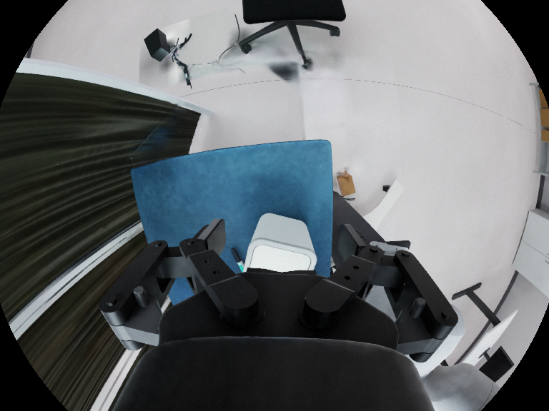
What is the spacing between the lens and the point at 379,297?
0.385 meters

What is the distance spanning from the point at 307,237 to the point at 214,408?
0.436 m

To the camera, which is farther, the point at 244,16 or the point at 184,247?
the point at 244,16

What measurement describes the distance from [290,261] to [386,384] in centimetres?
38.0

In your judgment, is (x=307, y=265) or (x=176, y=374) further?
(x=307, y=265)

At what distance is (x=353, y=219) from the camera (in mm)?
773

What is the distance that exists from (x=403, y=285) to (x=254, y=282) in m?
0.086

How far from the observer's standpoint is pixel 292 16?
22.05 inches

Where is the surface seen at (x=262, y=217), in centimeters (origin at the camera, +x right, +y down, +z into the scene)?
(-2.9, 3.1, 49.9)

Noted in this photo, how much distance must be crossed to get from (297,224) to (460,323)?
1.387 ft

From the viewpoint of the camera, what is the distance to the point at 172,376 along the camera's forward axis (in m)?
0.018

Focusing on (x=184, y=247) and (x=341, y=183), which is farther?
(x=341, y=183)

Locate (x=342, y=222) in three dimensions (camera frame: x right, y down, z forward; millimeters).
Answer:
(262, 67, 739)

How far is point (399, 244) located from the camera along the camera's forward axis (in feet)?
1.745

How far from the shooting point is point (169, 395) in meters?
0.015

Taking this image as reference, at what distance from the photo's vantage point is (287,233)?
428mm

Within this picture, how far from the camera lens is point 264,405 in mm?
14
